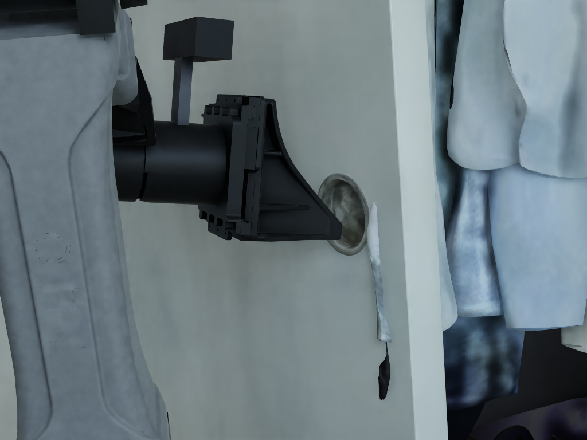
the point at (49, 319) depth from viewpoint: 0.37 m
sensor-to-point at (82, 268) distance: 0.36 m
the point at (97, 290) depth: 0.37 m
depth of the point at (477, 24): 0.74 m
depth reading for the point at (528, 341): 1.53 m
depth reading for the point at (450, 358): 0.85 m
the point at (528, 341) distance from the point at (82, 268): 1.26 m
